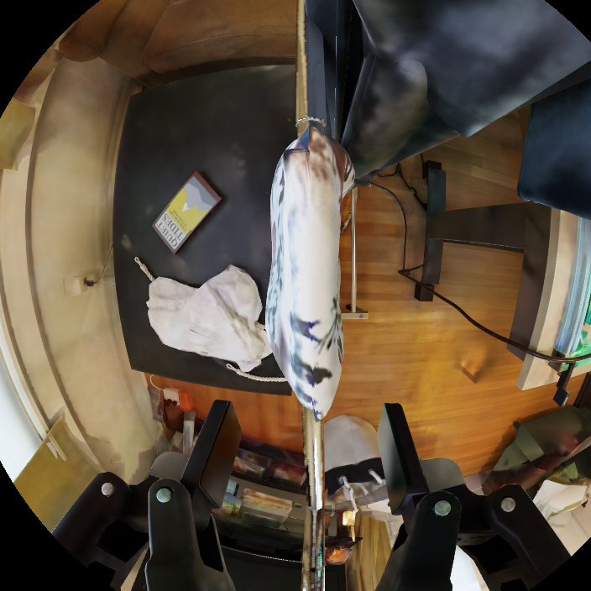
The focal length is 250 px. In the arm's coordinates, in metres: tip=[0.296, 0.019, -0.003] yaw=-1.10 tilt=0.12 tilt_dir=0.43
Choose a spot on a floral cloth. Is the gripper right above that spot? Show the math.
Floral cloth: at (295, 307)
Going straight down, the gripper lands at: (312, 343)
Error right in the picture ≈ -0.011 m
Error up in the picture ≈ 0.023 m
Picture right, in the arm's axes = (cos(yaw), sin(yaw)) = (cos(-1.10), sin(-1.10)) = (0.454, -0.891)
Picture up, in the arm's axes = (-sin(yaw), cos(yaw)) = (0.891, 0.454)
Move = error right · picture right + error up · picture up = -0.011 · (0.454, -0.891) + 0.023 · (0.891, 0.454) = (0.015, 0.020) m
New position = tip + move = (0.296, 0.019) + (0.015, 0.020) = (0.311, 0.039) m
Distance to move = √(0.015² + 0.020²) = 0.025 m
Lined up (within 0.02 m)? 0.025 ≥ 0.02, so no
